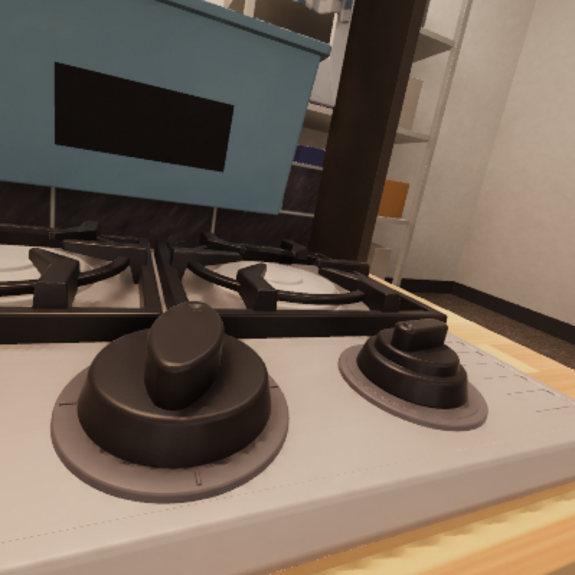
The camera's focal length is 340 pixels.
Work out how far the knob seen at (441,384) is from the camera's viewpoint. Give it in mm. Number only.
110
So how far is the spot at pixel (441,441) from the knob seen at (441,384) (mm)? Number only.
17
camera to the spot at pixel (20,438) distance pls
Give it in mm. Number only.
71
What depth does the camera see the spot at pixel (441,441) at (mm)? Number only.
100
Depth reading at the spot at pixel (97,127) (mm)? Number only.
208
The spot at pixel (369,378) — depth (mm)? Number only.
118
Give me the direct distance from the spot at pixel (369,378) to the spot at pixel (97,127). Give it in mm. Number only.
223
